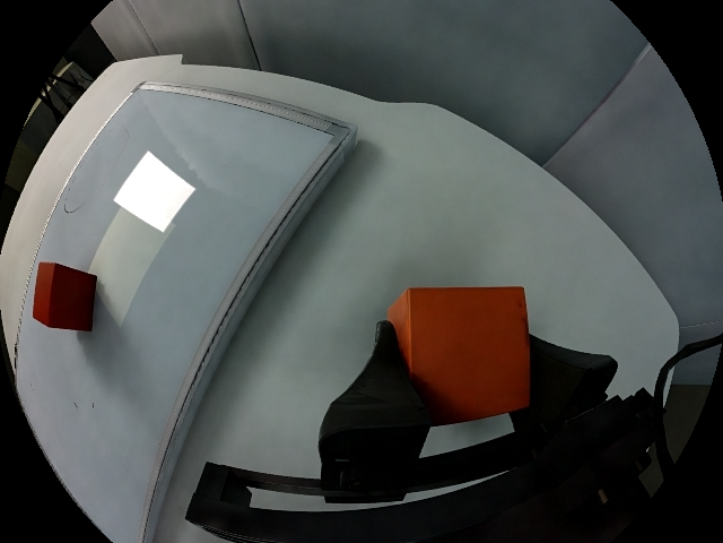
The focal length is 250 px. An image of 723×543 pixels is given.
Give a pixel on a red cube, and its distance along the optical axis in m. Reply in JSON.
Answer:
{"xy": [81, 290], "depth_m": 0.116}

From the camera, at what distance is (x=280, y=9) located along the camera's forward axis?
16.5 cm

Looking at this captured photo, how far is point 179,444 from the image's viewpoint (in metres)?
0.121

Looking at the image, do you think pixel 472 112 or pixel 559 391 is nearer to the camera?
pixel 559 391

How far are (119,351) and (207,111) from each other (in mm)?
223

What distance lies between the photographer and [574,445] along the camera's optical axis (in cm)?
2.3

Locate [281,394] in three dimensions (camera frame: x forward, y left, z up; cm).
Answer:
(14.2, 5.0, -7.7)

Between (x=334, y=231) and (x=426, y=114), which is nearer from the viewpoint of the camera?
(x=334, y=231)

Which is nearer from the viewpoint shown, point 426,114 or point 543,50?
point 543,50

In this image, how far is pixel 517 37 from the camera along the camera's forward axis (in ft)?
0.350

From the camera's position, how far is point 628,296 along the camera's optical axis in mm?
158

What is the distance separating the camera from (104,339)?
125 millimetres

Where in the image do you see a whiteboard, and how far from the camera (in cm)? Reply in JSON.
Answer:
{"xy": [157, 234], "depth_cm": 14.6}

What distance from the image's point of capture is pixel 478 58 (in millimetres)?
145

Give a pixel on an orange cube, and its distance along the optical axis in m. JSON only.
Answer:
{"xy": [462, 364], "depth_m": 0.078}

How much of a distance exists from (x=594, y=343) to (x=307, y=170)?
0.898ft

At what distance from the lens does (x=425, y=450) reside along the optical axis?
134 millimetres

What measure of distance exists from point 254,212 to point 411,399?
0.475 ft

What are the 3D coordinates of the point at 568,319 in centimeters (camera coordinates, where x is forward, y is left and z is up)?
(15.4, -16.7, -3.9)

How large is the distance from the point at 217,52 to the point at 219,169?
0.340m
